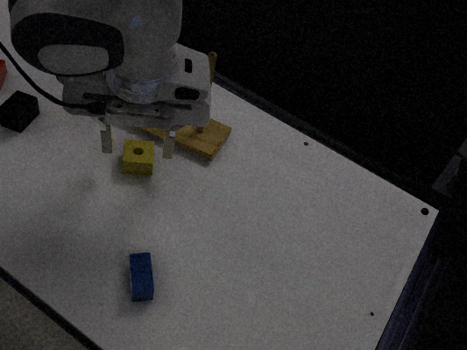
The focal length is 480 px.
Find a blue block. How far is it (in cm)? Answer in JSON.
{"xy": [144, 276], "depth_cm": 64.5}
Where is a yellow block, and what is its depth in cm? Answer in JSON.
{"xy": [142, 164], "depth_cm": 77.9}
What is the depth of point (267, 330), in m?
0.657
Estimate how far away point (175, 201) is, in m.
0.775
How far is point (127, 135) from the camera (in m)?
0.853
